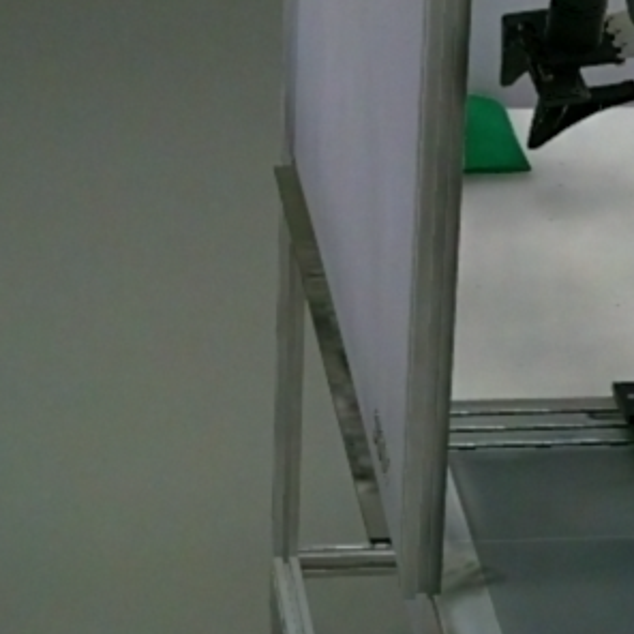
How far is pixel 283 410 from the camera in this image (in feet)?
10.915

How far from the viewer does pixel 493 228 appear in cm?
281.9

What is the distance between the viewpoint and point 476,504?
2.293 meters

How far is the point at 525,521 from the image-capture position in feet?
7.446

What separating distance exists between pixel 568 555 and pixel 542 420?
23.8 centimetres

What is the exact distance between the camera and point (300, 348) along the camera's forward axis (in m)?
3.296

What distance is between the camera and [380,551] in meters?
3.426

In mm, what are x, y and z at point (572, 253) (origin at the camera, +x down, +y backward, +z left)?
(-61, -2767, -246)

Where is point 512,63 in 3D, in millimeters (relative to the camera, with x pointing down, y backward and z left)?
(-256, -2897, -197)

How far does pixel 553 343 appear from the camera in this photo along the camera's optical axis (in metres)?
2.583

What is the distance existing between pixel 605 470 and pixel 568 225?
0.523 m

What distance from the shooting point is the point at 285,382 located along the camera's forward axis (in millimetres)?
3312

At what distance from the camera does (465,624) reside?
2123mm

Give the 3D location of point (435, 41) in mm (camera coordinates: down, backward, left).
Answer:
(-189, -1975, -82)
